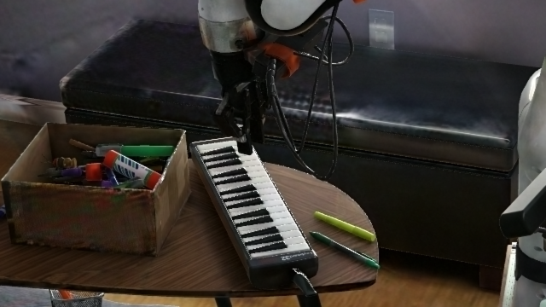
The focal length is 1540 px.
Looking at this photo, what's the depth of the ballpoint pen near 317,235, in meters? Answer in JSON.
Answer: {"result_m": 2.26}
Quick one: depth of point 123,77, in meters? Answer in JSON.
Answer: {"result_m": 4.01}
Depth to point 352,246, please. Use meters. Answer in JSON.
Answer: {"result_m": 2.25}
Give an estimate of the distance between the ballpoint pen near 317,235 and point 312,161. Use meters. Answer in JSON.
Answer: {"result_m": 1.57}
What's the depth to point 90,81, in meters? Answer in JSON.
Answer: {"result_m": 4.00}
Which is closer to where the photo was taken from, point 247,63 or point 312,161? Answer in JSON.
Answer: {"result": "point 247,63"}
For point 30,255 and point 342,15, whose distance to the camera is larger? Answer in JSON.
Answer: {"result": "point 342,15"}
